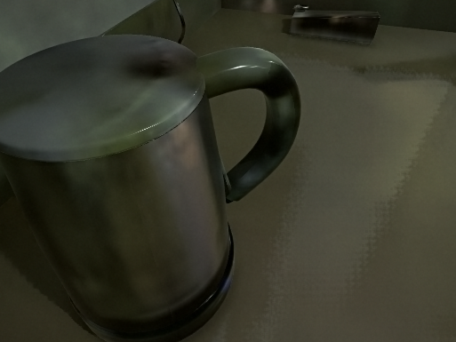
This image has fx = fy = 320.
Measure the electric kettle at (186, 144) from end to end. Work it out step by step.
Physical span ≈ 17.4 cm
Opposite edges: (29, 226), (298, 87)
Apparent span = √((298 − 29)² + (226 − 87)²) = 303 px
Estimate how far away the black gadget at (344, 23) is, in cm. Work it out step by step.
Physical span ≈ 16.6 cm
Opposite edges: (292, 17), (376, 28)
Apparent span = √((376 − 292)² + (28 − 17)²) = 85 px
Distance = focal length × physical span / apparent span = 320 × 16.6 / 85 = 62.5 cm
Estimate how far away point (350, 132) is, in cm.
45.5
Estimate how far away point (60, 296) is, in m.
0.294
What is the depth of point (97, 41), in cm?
21.1
